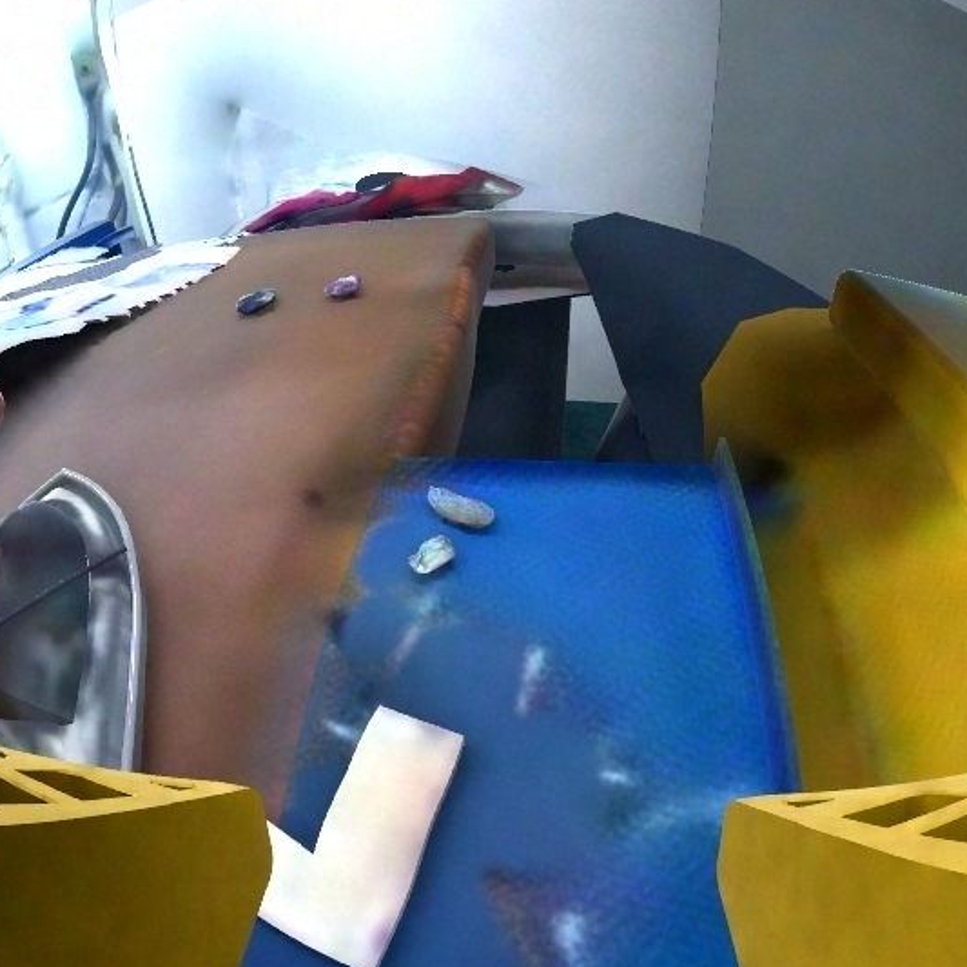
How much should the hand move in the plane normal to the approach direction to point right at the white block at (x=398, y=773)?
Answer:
3.1cm to the left, then 3.3cm down
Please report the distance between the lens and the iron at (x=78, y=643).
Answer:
13.4cm
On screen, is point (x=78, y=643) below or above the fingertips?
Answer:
above
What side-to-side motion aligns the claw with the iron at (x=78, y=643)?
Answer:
15.0cm to the left
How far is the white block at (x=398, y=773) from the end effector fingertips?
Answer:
8.8cm
